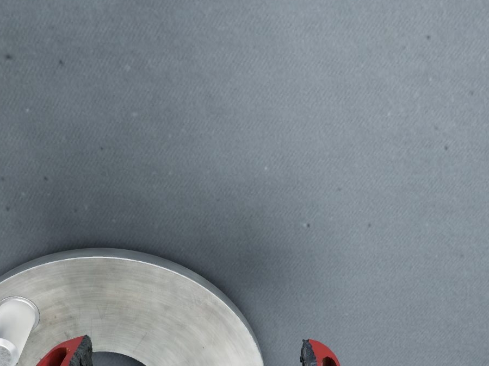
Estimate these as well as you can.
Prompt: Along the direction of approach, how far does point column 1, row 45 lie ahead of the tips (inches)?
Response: Approx. 1.8 inches.

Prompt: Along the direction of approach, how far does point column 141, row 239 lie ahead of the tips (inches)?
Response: Approx. 2.3 inches.

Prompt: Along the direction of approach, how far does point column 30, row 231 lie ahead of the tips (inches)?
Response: Approx. 2.2 inches.

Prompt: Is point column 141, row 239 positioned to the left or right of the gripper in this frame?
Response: Left.

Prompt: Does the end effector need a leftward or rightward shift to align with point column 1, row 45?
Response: Left.

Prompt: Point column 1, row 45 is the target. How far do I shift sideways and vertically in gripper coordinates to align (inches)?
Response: Left: 2.7 inches; up: 3.4 inches.

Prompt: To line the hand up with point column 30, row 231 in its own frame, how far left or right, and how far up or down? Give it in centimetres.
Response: Left: 6.6 centimetres; up: 1.4 centimetres.

